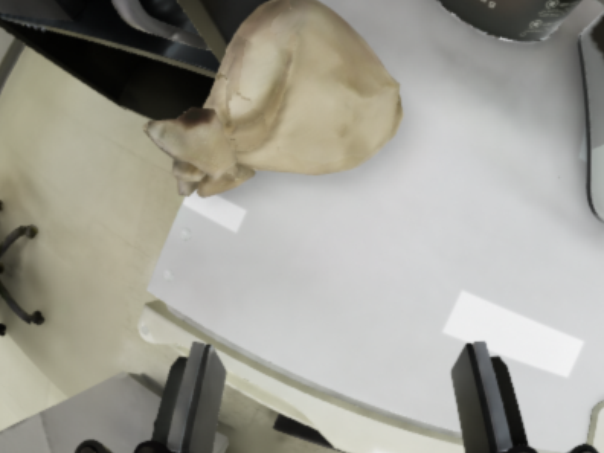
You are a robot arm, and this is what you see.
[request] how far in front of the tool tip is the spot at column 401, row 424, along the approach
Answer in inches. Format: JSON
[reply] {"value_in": 0.9}
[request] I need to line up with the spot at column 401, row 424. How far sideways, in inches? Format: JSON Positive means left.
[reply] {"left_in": -1.9}
